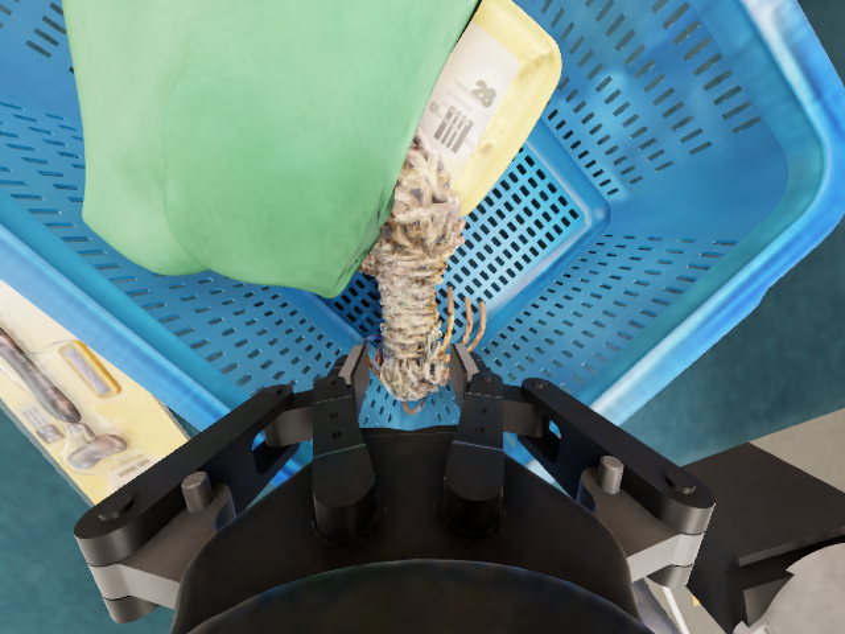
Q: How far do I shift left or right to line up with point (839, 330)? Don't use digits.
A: Right three hundred forty-three millimetres
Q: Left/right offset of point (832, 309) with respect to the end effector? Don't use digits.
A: Right three hundred thirty-three millimetres
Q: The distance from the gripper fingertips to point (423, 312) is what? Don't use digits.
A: Forty-two millimetres
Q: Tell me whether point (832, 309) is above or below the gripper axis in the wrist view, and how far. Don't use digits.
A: Up nine millimetres
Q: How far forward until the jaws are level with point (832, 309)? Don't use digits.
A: Sixty-four millimetres
